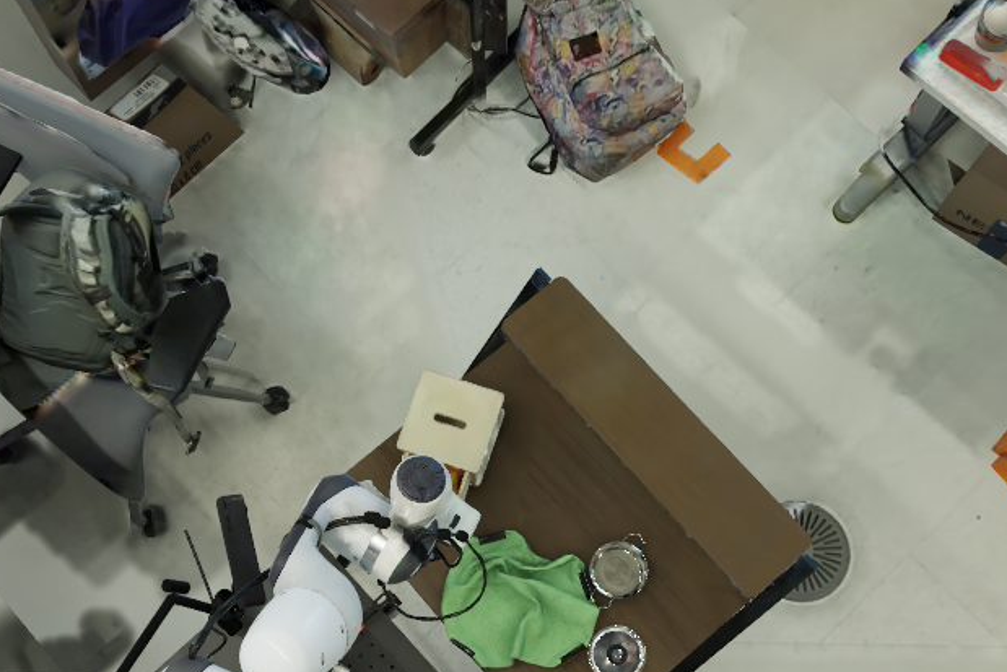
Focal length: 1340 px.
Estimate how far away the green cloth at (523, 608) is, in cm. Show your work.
Actual size: about 19.5 cm
Opposite edges: (506, 666), (540, 557)
Apparent size = sqrt((540 - 506)^2 + (666 - 557)^2) = 114 px
Distance from the camera = focal length * actual size / apparent size = 1340 * 19.5 / 114 = 229.2 cm
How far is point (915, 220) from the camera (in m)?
3.27
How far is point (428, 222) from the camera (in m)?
3.32
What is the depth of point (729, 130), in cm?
336.3
